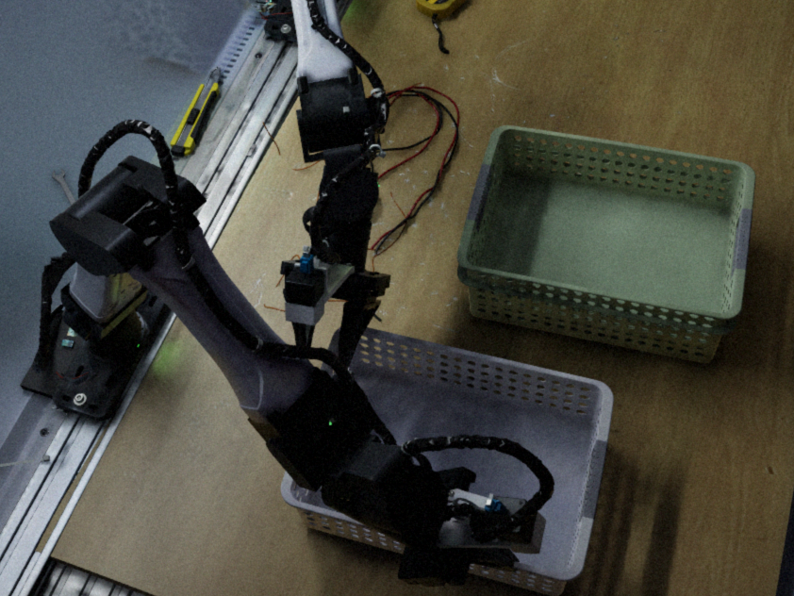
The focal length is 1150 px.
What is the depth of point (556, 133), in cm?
133.3
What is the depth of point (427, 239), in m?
1.403
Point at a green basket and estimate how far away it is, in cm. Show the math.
Pixel: (619, 228)
Edges: (471, 200), (748, 248)
Apparent span = √((748 - 471)² + (248 - 200)²) = 281 px
Actual span ≈ 29.5 cm
Depth = focal length × actual span / apparent span = 1150 × 29.5 / 281 = 120.7 cm
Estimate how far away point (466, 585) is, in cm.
113.4
